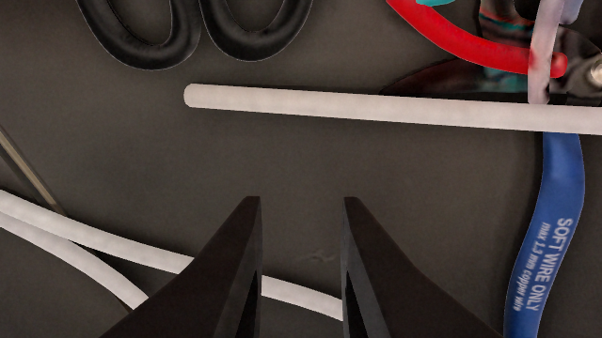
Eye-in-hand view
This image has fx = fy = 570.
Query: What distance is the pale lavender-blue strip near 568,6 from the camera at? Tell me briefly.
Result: Looks like 129 millimeters.
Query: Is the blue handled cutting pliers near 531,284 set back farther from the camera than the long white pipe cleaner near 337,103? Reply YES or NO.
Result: YES
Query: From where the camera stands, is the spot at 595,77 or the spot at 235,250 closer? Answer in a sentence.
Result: The spot at 235,250 is nearer the lens.
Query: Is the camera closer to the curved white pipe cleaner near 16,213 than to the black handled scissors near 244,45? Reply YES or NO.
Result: NO
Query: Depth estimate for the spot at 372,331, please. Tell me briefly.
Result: Depth: 76 millimeters.
